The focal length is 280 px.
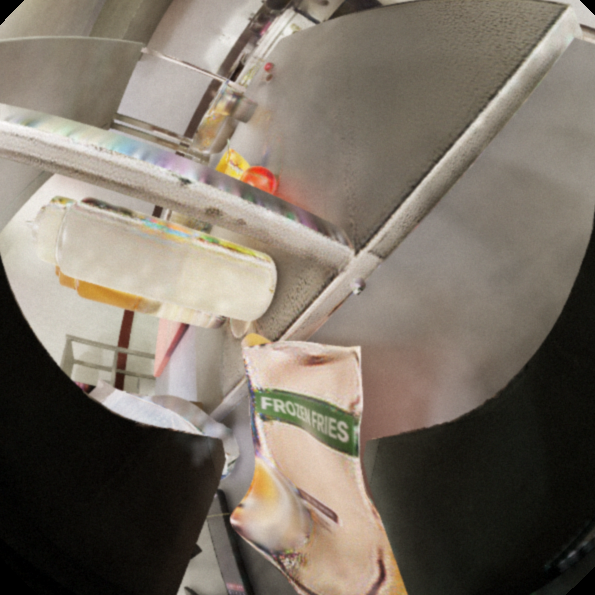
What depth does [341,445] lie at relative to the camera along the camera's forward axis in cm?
12.7

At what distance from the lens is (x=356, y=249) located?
0.18 metres

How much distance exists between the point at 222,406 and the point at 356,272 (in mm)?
243

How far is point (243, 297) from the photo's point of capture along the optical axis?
24.1 cm

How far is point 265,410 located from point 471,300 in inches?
6.38

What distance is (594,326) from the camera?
16mm

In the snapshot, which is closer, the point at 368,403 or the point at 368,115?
the point at 368,403

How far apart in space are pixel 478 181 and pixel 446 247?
0.151 feet

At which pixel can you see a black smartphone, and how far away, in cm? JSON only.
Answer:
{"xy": [235, 560], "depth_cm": 22.0}

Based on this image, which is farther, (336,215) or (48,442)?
(336,215)

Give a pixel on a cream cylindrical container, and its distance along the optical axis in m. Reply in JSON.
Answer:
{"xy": [105, 250], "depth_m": 0.173}

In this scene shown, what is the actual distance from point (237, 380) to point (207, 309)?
0.09 meters

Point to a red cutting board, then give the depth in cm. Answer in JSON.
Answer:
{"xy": [165, 351], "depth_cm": 71.9}

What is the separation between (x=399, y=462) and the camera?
0.200ft

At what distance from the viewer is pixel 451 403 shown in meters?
0.12

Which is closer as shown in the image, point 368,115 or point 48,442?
point 48,442

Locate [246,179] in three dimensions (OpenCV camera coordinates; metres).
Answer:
(-0.060, -0.138, 0.302)

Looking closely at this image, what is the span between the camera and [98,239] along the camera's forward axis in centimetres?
16.9

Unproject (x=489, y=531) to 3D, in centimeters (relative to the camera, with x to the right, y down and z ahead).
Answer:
(2.9, 3.6, 2.4)

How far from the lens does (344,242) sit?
0.585 feet
